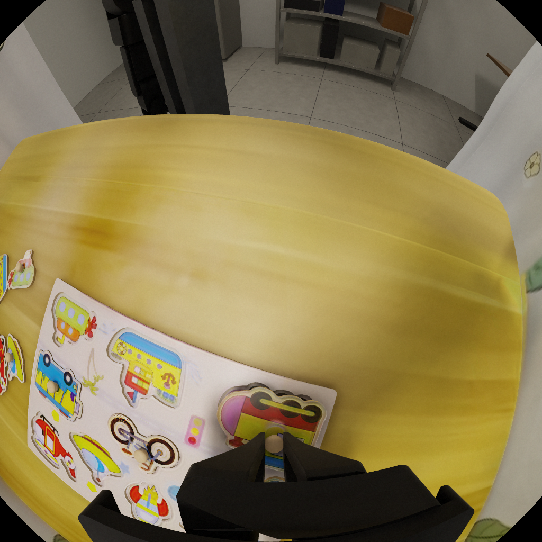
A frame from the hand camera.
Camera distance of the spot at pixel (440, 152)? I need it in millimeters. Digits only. 1227
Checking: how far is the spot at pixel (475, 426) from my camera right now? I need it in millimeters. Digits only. 142
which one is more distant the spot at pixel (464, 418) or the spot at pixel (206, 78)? spot at pixel (206, 78)
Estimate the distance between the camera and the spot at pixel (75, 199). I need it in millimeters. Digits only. 218
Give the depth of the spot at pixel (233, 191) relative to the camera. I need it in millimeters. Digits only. 214
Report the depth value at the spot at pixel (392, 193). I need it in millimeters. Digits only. 215
